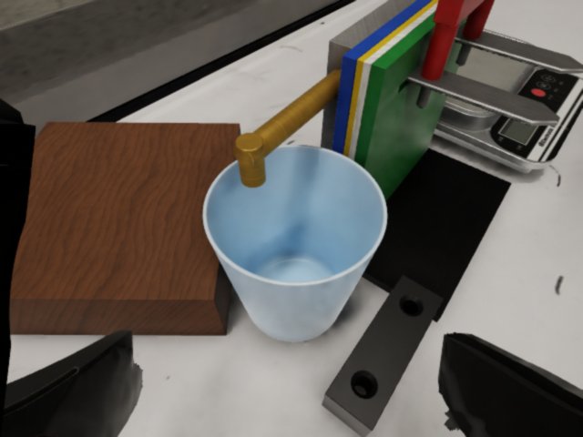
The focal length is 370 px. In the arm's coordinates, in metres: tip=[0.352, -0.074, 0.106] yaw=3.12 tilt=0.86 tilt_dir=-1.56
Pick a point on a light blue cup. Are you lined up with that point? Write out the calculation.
Light blue cup: pixel (296, 232)
Where the gripper would land if lowered vertically: (292, 415)
Gap right in the image ≈ 0.002 m
Gap up in the image ≈ 0.091 m
Image right, in the arm's axes = (cos(yaw), sin(yaw)) = (cos(3.12), sin(3.12)) = (-1.000, 0.022)
Image up, in the arm's axes = (-sin(yaw), cos(yaw)) = (-0.022, -1.000)
Move = gap right × image right + gap up × image up = 0.002 × (-1.000, 0.022) + 0.091 × (-0.022, -1.000) = (-0.004, -0.091) m
Target = tip + move = (0.352, -0.074) + (-0.004, -0.091) = (0.348, -0.165) m
Length of the move = √((-0.004)² + (-0.091)²) = 0.091 m
Lined up (within 0.02 m)? 0.091 ≥ 0.02, so no
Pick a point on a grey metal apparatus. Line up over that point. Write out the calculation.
Grey metal apparatus: pixel (422, 229)
Where the gripper would land if lowered vertically: (292, 415)
Gap right in the image ≈ 0.085 m
Gap up in the image ≈ 0.108 m
Image right, in the arm's axes = (cos(yaw), sin(yaw)) = (cos(3.12), sin(3.12)) = (-1.000, 0.022)
Image up, in the arm's axes = (-sin(yaw), cos(yaw)) = (-0.022, -1.000)
Move = gap right × image right + gap up × image up = 0.085 × (-1.000, 0.022) + 0.108 × (-0.022, -1.000) = (-0.087, -0.106) m
Target = tip + move = (0.352, -0.074) + (-0.087, -0.106) = (0.265, -0.180) m
Length of the move = √((-0.087)² + (-0.106)²) = 0.137 m
Lined up before moving (within 0.02 m)? 0.137 ≥ 0.02, so no
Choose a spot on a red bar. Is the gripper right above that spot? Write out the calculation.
Red bar: pixel (449, 27)
Where the gripper would land if lowered vertically: (292, 415)
Gap right in the image ≈ 0.060 m
Gap up in the image ≈ 0.108 m
Image right, in the arm's axes = (cos(yaw), sin(yaw)) = (cos(3.12), sin(3.12)) = (-1.000, 0.022)
Image up, in the arm's axes = (-sin(yaw), cos(yaw)) = (-0.022, -1.000)
Move = gap right × image right + gap up × image up = 0.060 × (-1.000, 0.022) + 0.108 × (-0.022, -1.000) = (-0.062, -0.107) m
Target = tip + move = (0.352, -0.074) + (-0.062, -0.107) = (0.290, -0.181) m
Length of the move = √((-0.062)² + (-0.107)²) = 0.124 m
Lined up (within 0.02 m)? 0.124 ≥ 0.02, so no
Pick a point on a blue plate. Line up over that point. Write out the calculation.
Blue plate: pixel (352, 55)
Where the gripper would land if lowered vertically: (292, 415)
Gap right in the image ≈ 0.022 m
Gap up in the image ≈ 0.099 m
Image right, in the arm's axes = (cos(yaw), sin(yaw)) = (cos(3.12), sin(3.12)) = (-1.000, 0.022)
Image up, in the arm's axes = (-sin(yaw), cos(yaw)) = (-0.022, -1.000)
Move = gap right × image right + gap up × image up = 0.022 × (-1.000, 0.022) + 0.099 × (-0.022, -1.000) = (-0.024, -0.099) m
Target = tip + move = (0.352, -0.074) + (-0.024, -0.099) = (0.328, -0.173) m
Length of the move = √((-0.024)² + (-0.099)²) = 0.102 m
Lined up before moving (within 0.02 m)? 0.102 ≥ 0.02, so no
